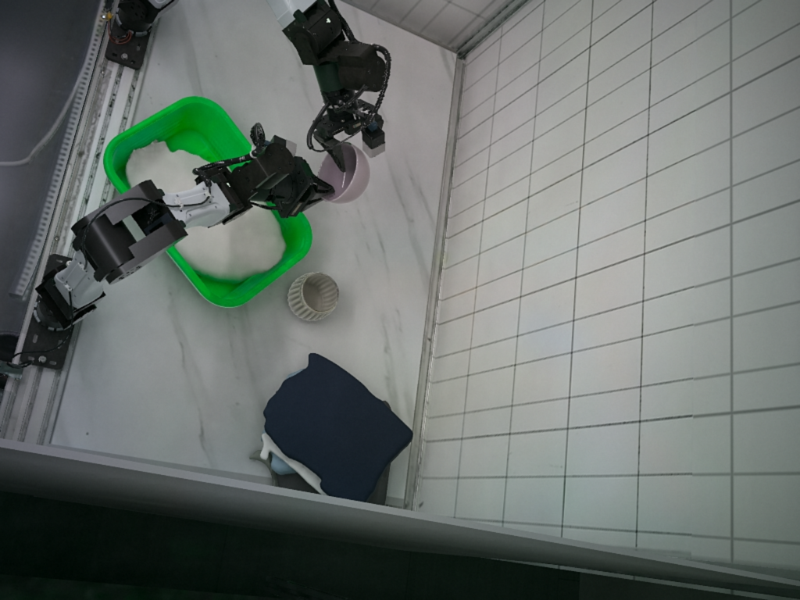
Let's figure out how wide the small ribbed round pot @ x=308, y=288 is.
0.3 feet
